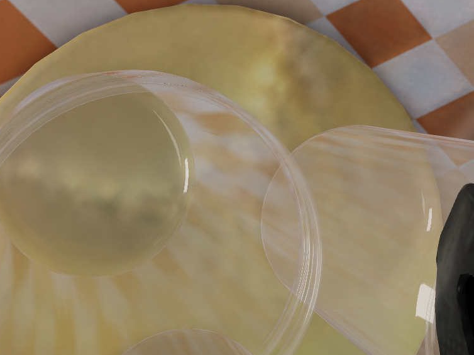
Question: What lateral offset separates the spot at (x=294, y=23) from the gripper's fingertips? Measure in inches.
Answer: 2.6 inches to the right.

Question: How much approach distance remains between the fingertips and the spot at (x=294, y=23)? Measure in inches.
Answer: 7.0 inches.

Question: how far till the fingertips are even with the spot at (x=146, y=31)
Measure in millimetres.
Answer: 165 millimetres.

